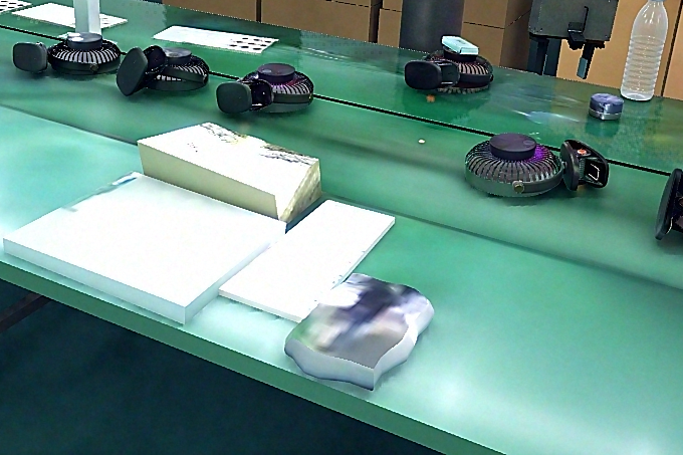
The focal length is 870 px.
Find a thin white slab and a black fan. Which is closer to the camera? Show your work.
Thin white slab: at (325, 239), depth: about 119.8 cm
Black fan: at (500, 169), depth: about 136.3 cm
Comparison: 119.8 < 136.3
Answer: thin white slab
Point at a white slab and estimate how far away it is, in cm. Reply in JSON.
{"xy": [175, 230], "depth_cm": 117.7}
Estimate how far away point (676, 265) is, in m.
1.199
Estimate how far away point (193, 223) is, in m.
1.197
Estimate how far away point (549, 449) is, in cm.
85.0
